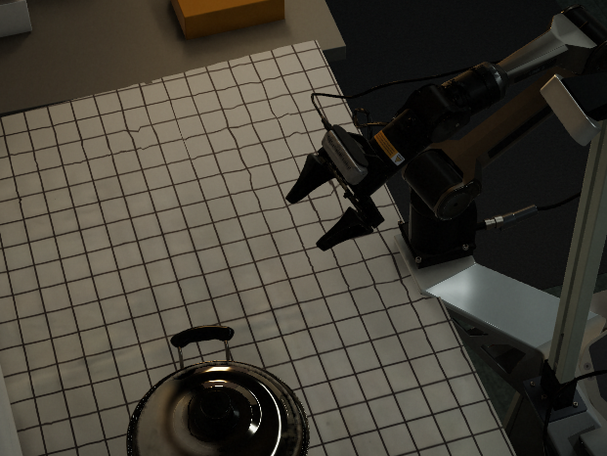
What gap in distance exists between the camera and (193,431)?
1.602m

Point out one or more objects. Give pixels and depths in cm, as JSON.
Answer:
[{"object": "silver pot", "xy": [221, 334], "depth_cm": 172.1}]

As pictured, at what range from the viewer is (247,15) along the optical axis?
2328 mm

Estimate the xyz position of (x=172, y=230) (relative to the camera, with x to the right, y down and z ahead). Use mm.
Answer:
(-200, 4, 2039)

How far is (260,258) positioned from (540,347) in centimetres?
43.4

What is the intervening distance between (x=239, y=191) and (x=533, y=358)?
0.518m

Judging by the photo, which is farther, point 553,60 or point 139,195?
point 139,195

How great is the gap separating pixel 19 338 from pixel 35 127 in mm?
429

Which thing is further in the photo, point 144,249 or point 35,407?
point 144,249

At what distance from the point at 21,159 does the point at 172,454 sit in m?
0.731

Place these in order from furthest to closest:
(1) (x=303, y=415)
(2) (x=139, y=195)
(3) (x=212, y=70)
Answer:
(3) (x=212, y=70) > (2) (x=139, y=195) > (1) (x=303, y=415)

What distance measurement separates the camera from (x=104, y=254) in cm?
200.9

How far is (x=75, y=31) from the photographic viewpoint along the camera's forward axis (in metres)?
2.347

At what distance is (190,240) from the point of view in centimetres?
202.6

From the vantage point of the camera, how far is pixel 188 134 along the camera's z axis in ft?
7.139

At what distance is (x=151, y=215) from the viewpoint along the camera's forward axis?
2060 mm

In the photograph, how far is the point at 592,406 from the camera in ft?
6.114

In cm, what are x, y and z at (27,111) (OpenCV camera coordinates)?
(-45.7, -19.4, 221.7)
